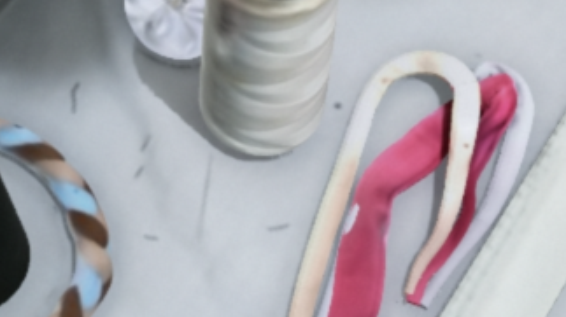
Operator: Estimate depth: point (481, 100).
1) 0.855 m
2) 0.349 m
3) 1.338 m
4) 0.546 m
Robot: 4) 0.546 m
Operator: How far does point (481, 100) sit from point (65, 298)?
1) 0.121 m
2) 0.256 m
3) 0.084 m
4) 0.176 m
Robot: 4) 0.176 m
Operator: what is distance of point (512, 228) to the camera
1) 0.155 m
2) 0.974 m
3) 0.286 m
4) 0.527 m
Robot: 4) 0.527 m
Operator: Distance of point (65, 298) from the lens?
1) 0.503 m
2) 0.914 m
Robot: 1) 0.503 m
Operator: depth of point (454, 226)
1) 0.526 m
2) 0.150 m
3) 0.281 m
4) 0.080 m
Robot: 1) 0.526 m
